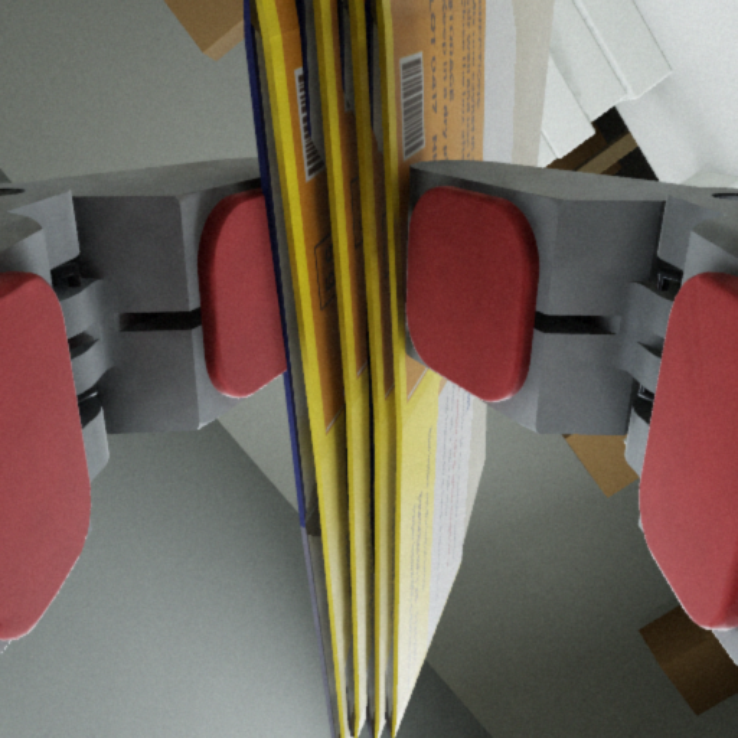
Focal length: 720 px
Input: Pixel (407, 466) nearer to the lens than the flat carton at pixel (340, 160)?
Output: Nope.
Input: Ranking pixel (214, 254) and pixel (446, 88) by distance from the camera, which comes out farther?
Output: Pixel (446, 88).
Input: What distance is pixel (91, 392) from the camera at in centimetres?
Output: 9.8 centimetres.
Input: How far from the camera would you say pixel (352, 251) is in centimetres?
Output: 12.3 centimetres.
